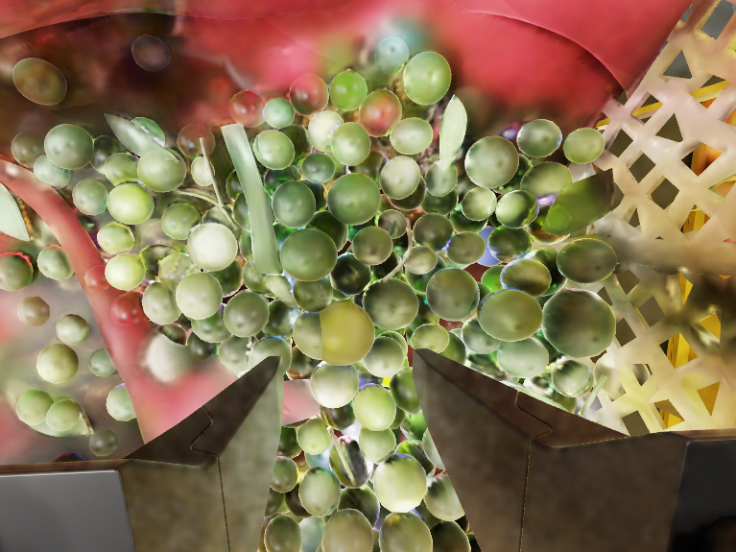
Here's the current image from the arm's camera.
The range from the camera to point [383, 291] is 15.4 cm.
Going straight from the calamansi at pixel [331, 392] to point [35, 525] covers 12.4 cm.
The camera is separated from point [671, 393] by 14.3 cm.
